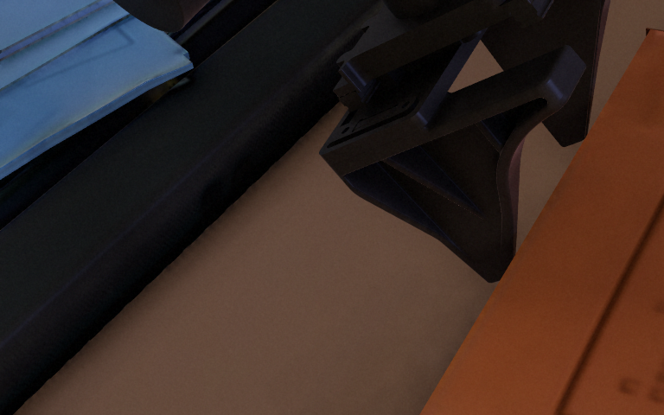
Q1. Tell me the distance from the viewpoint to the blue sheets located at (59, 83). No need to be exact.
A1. About 73 centimetres from the camera.

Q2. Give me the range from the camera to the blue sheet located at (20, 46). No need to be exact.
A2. Around 74 centimetres.

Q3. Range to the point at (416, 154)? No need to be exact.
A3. Depth: 56 centimetres.

